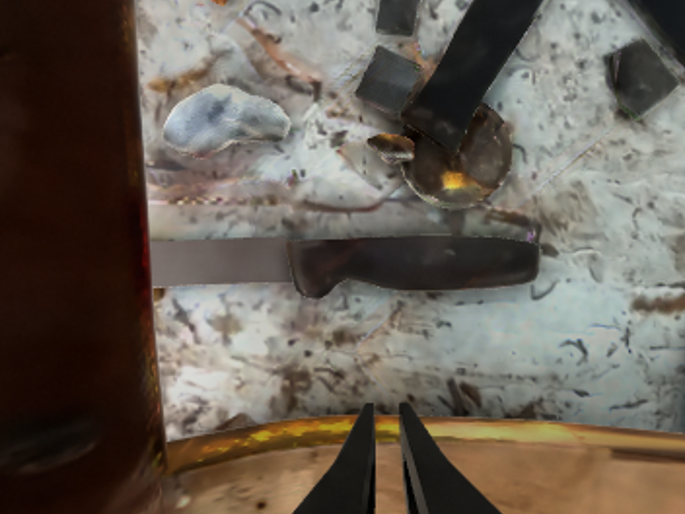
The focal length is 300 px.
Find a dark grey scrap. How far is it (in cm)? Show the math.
Position in the image: (378, 88)
Edges: (375, 106), (400, 56)
Size in pixels = sqrt((400 - 375)**2 + (106 - 56)**2) = 56 px
True size ~ 3.6 cm
Depth = focal length * true size / size in pixels = 300 * 3.6 / 56 = 19.3 cm
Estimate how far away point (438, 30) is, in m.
0.20
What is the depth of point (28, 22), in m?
0.11
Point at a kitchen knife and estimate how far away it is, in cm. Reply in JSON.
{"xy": [366, 259], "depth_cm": 17.9}
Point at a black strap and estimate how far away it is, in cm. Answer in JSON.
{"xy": [656, 4], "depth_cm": 19.1}
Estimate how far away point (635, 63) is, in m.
0.19
